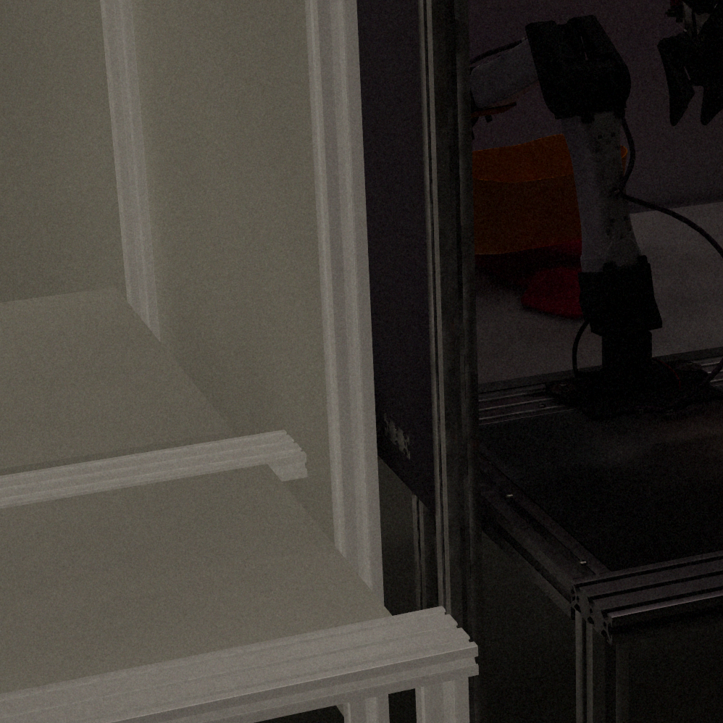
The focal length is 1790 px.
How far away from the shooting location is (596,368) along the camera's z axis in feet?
7.667

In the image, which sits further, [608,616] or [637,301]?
[637,301]

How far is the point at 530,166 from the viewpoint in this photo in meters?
2.813

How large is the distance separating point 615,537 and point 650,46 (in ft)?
4.576

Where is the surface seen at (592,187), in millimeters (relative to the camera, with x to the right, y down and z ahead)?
(284, -214, 2193)

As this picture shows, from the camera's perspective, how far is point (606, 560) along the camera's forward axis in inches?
70.03

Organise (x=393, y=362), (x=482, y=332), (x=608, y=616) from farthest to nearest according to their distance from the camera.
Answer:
(x=482, y=332) → (x=393, y=362) → (x=608, y=616)

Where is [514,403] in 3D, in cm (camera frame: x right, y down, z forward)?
(19.0, 5.2, 221.7)

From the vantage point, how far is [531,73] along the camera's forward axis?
226.2 centimetres

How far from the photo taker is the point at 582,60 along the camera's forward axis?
2196 millimetres

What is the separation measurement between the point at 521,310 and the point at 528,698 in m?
0.793

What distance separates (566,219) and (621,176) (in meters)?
0.436

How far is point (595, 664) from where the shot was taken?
1.729m

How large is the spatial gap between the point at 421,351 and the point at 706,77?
80.7 centimetres

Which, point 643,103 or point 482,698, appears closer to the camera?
point 482,698

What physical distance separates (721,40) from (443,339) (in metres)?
0.913

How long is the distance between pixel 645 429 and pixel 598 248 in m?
0.240

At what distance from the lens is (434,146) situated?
179.6 cm

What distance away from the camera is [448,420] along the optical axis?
6.192 ft

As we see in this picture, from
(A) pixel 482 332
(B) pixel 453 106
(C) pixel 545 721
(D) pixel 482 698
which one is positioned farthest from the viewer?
(C) pixel 545 721

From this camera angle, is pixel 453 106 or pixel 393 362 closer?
pixel 453 106

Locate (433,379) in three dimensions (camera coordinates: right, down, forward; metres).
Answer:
(0.077, 0.019, 1.900)

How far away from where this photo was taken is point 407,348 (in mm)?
2083
